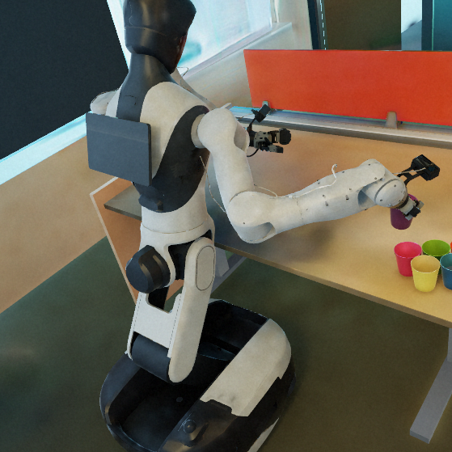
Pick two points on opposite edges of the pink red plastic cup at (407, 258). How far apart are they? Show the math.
Real size ≈ 10.3 cm
Edges: (407, 241), (407, 276)
Apparent size = 276 - 241 = 35 px
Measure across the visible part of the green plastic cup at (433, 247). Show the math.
Real size ≈ 7.6 cm
Edges: (422, 243), (447, 253)
Apparent size = √((447 - 422)² + (253 - 243)²) = 27 px
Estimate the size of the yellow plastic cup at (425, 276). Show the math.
Real size ≈ 10.4 cm
Edges: (425, 255), (425, 291)
Apparent size = 291 - 255 = 36 px
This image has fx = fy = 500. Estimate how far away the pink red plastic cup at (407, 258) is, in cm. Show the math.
Depth = focal length · real size / apparent size = 500 · 10.3 / 35 = 147.1 cm
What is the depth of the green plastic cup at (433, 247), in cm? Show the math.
Depth = focal length · real size / apparent size = 500 · 7.6 / 27 = 140.7 cm
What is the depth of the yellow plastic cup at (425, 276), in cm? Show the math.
Depth = focal length · real size / apparent size = 500 · 10.4 / 36 = 144.4 cm
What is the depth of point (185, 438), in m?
1.618
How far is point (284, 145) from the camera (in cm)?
238.0
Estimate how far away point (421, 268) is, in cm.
145.3
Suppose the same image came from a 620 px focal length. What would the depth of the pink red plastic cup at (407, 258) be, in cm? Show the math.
Depth = focal length · real size / apparent size = 620 · 10.3 / 35 = 182.5 cm
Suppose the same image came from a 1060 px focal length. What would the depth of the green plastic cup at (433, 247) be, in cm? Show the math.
Depth = focal length · real size / apparent size = 1060 · 7.6 / 27 = 298.4 cm
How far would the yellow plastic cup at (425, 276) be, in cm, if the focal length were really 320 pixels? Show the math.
Depth = focal length · real size / apparent size = 320 · 10.4 / 36 = 92.4 cm
